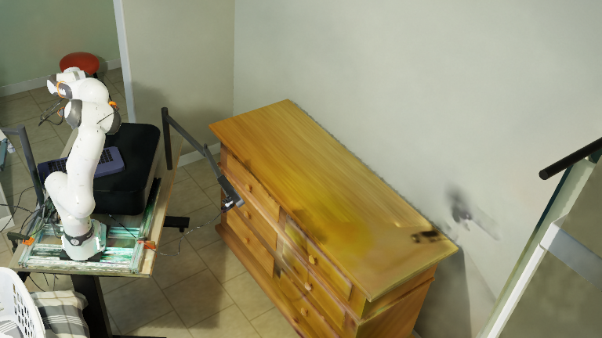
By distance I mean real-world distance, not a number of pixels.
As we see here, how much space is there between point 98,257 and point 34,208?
149.6cm

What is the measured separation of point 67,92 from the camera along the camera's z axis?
2.400 meters

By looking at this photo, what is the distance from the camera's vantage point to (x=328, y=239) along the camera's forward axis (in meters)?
2.588

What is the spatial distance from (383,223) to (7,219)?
7.720 feet

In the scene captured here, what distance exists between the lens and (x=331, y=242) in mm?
2571

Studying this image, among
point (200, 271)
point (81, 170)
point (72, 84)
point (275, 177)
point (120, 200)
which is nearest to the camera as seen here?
point (81, 170)

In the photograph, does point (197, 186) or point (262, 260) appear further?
point (197, 186)

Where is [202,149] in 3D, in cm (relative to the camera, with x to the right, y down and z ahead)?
(-45.2, -9.2, 263.7)

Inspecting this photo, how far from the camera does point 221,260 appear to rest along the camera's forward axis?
354.4 centimetres

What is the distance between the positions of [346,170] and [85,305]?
1.420 meters

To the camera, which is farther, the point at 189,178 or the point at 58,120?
the point at 58,120

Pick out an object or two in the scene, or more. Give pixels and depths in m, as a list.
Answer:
- white laundry basket [5, 286]: 2.227 m
- wooden furniture [303, 309]: 2.963 m

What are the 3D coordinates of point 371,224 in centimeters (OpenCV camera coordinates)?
(33.1, 26.1, 267.7)

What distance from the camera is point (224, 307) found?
3.284m

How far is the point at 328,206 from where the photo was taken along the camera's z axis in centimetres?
274.3

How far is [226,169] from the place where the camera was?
3267 millimetres

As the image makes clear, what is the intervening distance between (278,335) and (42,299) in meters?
1.263

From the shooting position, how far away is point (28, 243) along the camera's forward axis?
8.314 ft
